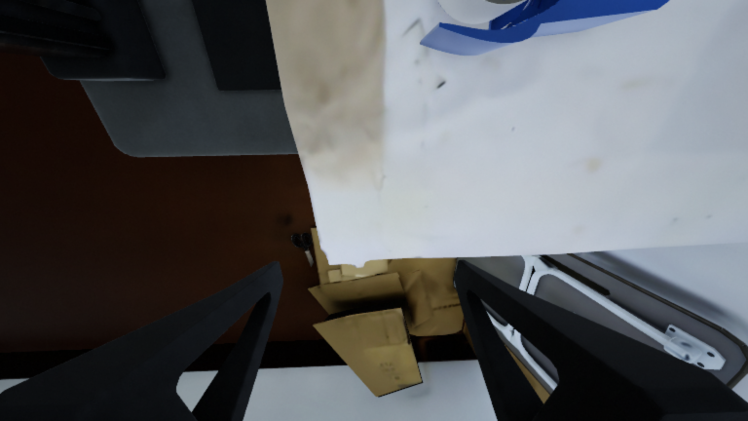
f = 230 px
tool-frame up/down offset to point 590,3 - Up 0.13 meters
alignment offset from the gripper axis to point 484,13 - Right 0.08 meters, up 0.13 meters
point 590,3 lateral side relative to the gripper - Right
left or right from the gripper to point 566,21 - Right
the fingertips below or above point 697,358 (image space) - Above
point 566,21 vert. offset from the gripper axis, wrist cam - Up 0.12 meters
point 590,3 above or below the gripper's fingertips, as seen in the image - Above
